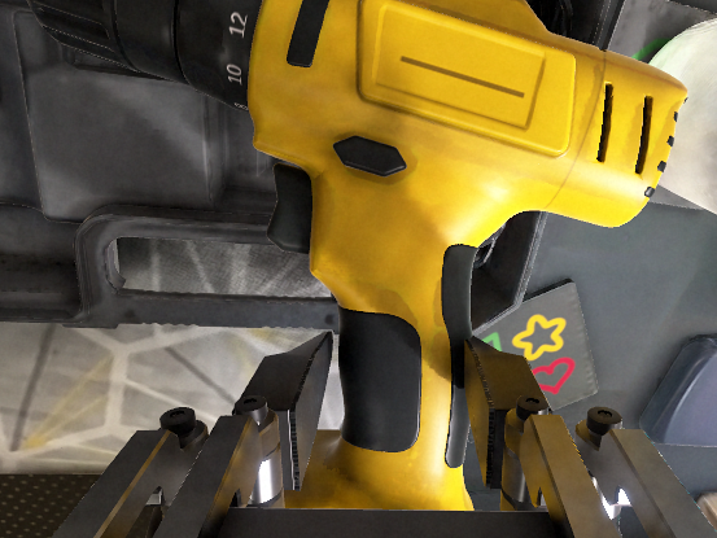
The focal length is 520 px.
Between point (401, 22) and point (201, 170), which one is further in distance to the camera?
point (201, 170)

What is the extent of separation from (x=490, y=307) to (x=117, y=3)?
17.6 cm

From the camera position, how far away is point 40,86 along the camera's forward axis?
7.09 inches

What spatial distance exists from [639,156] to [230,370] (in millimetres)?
217

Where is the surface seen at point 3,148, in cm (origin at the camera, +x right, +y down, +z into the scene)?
(-13.1, -4.5, 20.4)

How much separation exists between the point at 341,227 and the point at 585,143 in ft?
0.23

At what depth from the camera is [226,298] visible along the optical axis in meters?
0.21

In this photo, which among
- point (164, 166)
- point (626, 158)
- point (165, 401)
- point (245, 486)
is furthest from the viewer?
point (165, 401)

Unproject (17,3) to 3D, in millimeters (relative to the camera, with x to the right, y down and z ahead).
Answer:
(-113, -88, 183)

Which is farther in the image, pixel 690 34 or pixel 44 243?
pixel 44 243

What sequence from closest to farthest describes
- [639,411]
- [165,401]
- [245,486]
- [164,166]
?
[245,486]
[164,166]
[165,401]
[639,411]

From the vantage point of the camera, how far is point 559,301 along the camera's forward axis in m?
0.27

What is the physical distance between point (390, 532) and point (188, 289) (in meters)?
0.20

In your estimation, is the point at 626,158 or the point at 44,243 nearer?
the point at 626,158

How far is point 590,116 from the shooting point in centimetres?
12.8

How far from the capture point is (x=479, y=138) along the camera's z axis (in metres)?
0.13

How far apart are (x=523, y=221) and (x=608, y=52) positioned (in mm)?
92

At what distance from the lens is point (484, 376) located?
11.9cm

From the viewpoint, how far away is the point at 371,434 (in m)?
0.15

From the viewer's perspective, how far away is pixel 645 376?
0.31m

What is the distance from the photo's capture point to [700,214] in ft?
0.85

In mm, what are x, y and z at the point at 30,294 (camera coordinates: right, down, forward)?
(-127, 10, 214)

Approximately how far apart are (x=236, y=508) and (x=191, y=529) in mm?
12
